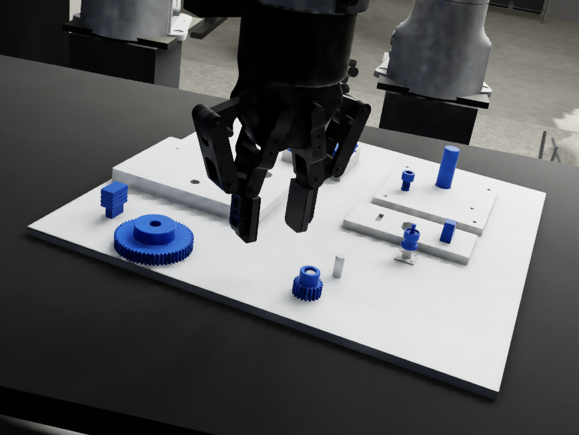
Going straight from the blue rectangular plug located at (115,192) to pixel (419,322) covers eleven inches.
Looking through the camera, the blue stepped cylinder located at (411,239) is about twenty-four inches away.
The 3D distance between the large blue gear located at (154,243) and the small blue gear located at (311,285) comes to five inches.
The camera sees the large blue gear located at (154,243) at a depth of twenty-three inches.
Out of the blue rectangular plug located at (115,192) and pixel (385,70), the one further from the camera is pixel (385,70).
